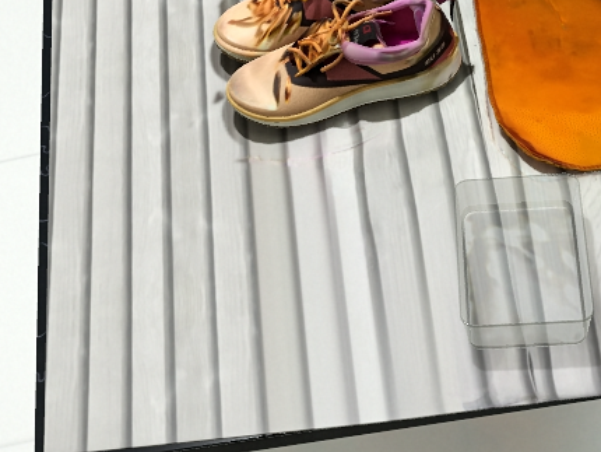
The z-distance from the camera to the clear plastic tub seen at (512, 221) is 1.51 m.
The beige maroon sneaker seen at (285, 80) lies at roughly 1.61 m from the camera.
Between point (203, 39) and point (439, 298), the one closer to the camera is point (439, 298).
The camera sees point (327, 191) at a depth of 1.57 m.
